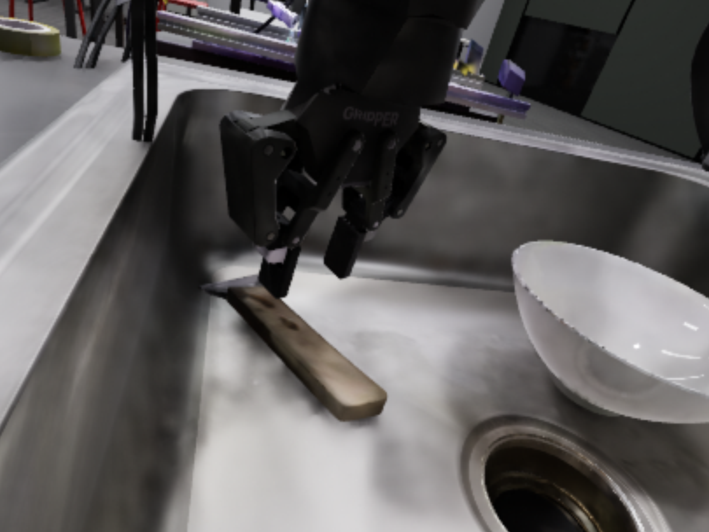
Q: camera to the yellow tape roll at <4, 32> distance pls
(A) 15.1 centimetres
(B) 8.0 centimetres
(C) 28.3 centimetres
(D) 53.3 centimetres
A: (C) 28.3 centimetres
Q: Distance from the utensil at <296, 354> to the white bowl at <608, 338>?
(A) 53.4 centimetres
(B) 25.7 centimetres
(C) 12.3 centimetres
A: (B) 25.7 centimetres
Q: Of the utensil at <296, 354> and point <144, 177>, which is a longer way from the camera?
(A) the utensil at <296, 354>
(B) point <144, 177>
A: (A) the utensil at <296, 354>
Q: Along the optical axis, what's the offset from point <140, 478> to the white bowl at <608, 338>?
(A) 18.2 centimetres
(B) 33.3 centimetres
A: (A) 18.2 centimetres
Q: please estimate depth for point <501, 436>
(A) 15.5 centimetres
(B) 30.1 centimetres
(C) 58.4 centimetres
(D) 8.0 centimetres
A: (B) 30.1 centimetres
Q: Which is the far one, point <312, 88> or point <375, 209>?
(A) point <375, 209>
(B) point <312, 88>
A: (A) point <375, 209>
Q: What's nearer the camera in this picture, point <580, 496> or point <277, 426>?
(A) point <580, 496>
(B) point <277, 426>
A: (B) point <277, 426>
